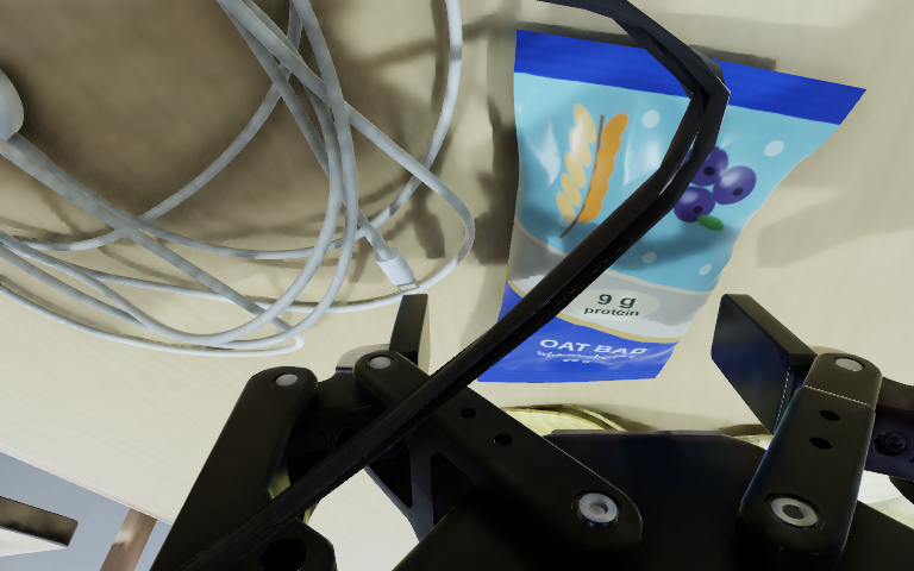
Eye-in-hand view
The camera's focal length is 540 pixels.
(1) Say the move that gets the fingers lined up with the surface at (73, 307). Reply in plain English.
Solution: That's 7.2 inches left and 0.7 inches down.
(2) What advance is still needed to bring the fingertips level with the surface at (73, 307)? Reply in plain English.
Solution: Looks like 1.3 inches.
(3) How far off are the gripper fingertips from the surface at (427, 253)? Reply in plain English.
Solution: Around 1.9 inches to the surface at (427, 253).
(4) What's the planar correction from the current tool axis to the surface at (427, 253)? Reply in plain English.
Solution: Shift 1.7 inches left and 0.5 inches up.
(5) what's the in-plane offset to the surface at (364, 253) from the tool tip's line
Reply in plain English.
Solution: I'd say 2.6 inches left and 0.5 inches up.
